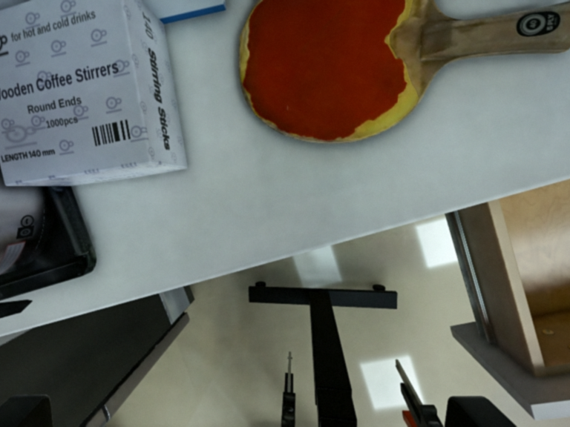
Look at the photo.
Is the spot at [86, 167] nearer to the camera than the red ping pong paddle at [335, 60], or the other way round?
The spot at [86, 167], it seems.
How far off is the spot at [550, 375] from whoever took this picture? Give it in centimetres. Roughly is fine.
I'd estimate 33 centimetres.
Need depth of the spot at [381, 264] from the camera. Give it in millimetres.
Maybe 1127 millimetres.
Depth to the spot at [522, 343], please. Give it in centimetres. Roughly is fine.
Somewhere near 34 centimetres.
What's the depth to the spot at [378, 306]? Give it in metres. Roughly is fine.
About 1.07 metres.
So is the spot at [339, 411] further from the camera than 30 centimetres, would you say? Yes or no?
yes
